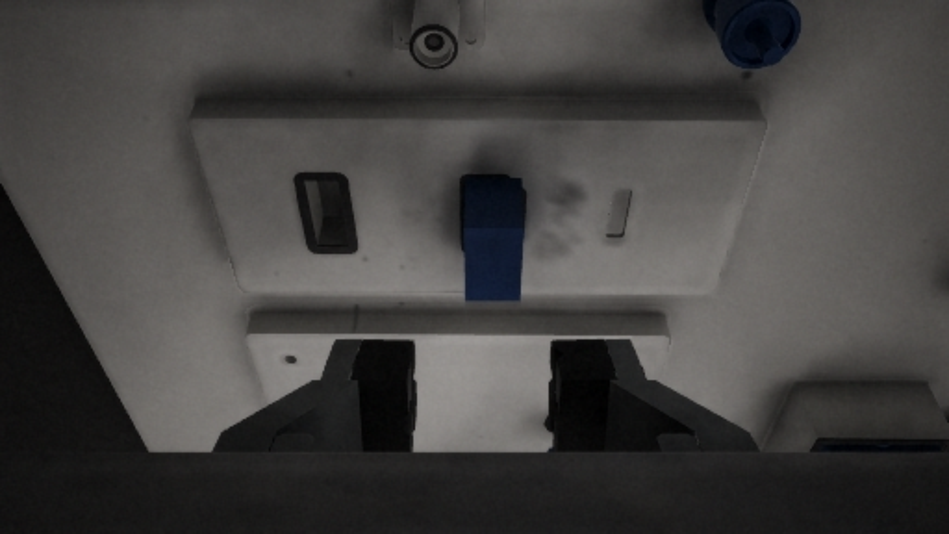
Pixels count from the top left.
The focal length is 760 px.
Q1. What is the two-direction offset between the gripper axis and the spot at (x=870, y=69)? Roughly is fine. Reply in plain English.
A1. Aligning the claw with the spot at (x=870, y=69) in the gripper frame takes 8 cm right and 5 cm up.

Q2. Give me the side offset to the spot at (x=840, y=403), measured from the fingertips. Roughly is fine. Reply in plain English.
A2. 10 cm right or so.

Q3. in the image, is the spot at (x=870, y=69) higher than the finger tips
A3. Yes.

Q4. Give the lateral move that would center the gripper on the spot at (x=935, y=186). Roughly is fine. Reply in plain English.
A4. 10 cm right to line up with the spot at (x=935, y=186).

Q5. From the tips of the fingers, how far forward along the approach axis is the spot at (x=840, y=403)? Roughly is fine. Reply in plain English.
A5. 6 cm forward.

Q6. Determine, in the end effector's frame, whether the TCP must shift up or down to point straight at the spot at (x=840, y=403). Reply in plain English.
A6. To aim directly at the spot at (x=840, y=403), the end effector must shift, in its own frame, down.

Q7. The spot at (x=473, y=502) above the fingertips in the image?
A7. No.

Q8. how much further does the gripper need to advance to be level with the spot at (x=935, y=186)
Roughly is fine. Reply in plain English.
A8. 4 cm or so.

